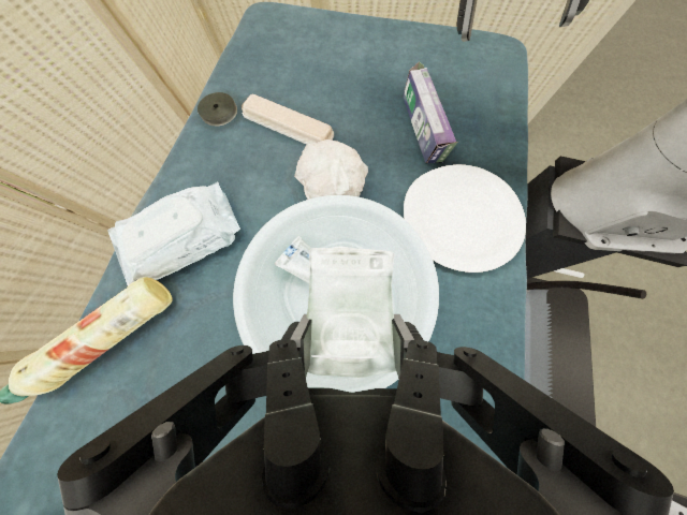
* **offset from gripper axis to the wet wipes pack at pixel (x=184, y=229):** Left 25.2 cm, up 5.9 cm
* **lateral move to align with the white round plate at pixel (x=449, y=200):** Right 18.1 cm
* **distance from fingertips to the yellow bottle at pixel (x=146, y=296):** 35.0 cm
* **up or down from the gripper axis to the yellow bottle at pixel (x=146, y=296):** Down
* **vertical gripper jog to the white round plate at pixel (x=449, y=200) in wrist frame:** Up 11.1 cm
